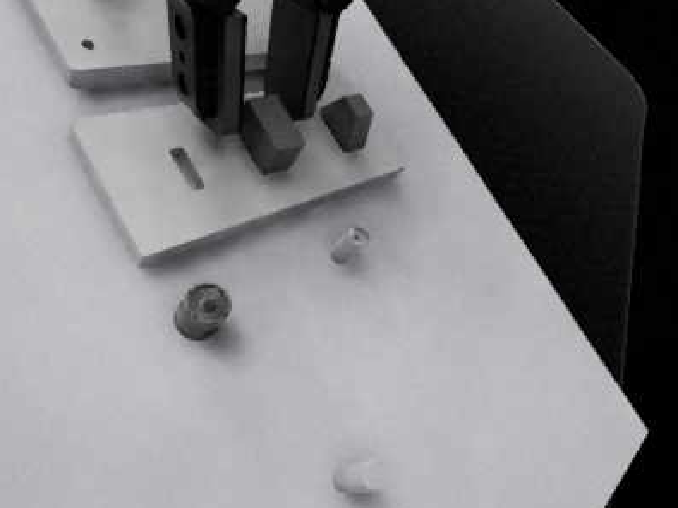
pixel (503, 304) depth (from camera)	20.7 cm.
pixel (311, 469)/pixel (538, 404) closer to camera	Pixel (311, 469).
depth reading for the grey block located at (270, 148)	15.6 cm.
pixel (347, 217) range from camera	18.8 cm.
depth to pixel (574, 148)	30.9 cm.
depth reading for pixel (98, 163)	14.3 cm.
